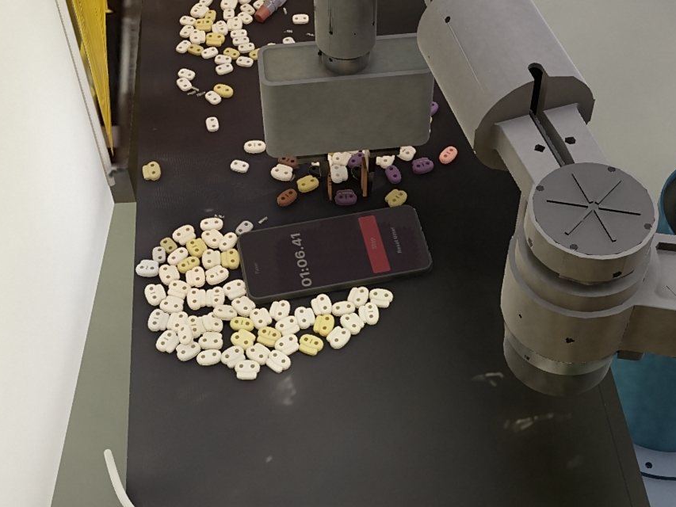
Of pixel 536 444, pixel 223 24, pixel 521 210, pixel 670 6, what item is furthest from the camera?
pixel 670 6

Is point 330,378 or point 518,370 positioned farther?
point 330,378

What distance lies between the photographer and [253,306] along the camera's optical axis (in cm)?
88.6

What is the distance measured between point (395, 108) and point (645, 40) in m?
1.504

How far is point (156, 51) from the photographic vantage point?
3.564 ft

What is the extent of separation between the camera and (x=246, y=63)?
3.501 ft

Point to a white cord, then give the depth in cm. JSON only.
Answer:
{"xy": [108, 455], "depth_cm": 83.5}

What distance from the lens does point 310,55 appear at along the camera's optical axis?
82.4cm

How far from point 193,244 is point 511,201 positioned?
0.953ft

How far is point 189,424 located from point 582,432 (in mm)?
307

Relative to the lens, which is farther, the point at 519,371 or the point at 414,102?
the point at 414,102

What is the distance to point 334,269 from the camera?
90.3 centimetres

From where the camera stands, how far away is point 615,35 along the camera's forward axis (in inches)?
86.25

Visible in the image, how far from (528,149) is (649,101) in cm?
162.1

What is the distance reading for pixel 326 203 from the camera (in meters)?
0.959

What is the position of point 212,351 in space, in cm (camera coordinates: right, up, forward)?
(-10.2, -8.0, 85.7)

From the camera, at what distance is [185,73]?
106.0cm

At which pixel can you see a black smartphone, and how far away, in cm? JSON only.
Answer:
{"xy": [322, 248], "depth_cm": 91.7}

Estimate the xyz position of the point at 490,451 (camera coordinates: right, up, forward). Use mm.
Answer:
(118, -153, 806)
